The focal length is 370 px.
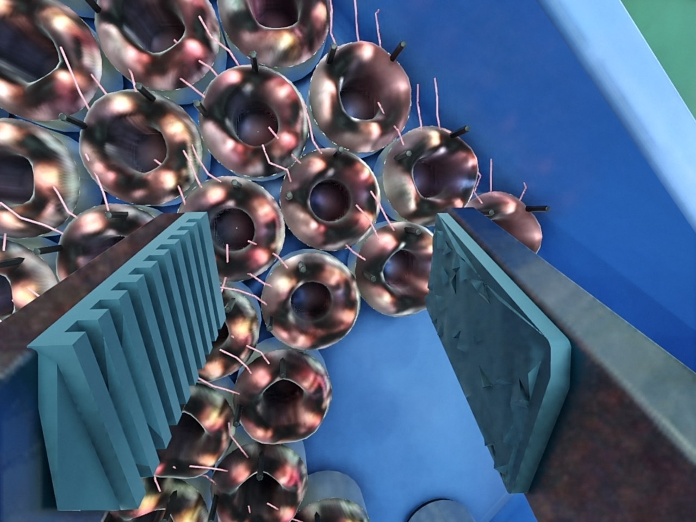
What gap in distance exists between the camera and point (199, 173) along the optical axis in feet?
0.40

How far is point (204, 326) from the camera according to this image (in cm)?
6.6

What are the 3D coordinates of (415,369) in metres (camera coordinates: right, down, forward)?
(0.030, 0.048, 0.163)

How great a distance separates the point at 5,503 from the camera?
0.03 meters

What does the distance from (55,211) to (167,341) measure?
89 millimetres

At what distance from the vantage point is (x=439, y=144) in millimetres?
125

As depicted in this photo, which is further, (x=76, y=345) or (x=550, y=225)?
(x=550, y=225)

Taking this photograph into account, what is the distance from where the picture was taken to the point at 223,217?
137 millimetres

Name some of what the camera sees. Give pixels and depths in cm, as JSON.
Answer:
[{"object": "copper coil", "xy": [269, 405], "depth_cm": 13.8}]

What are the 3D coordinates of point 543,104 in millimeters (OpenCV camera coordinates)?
(54, -44, 102)

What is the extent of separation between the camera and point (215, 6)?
0.429 ft

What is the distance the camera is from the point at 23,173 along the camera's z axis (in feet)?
0.40

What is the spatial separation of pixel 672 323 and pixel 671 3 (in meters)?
0.15

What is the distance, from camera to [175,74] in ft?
0.36

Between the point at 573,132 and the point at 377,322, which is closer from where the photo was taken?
the point at 573,132

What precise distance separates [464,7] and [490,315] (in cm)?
8.9

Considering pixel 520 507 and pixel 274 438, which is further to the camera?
pixel 520 507

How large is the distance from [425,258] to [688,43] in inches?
6.70
